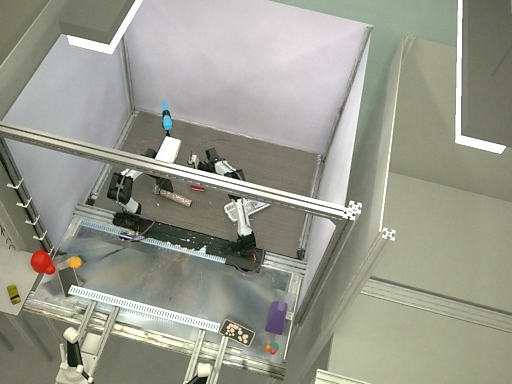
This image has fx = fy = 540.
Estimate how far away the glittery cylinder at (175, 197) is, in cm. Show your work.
Real size ≈ 23.5 cm
Edge pixels: (152, 187), (191, 205)
Apparent size = √((191 - 152)² + (205 - 187)²) = 43 px
Distance = focal length × real size / apparent size = 540 × 23.5 / 43 = 295.1 cm
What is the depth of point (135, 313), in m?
2.516
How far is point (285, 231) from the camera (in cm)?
285.0
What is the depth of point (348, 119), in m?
2.468
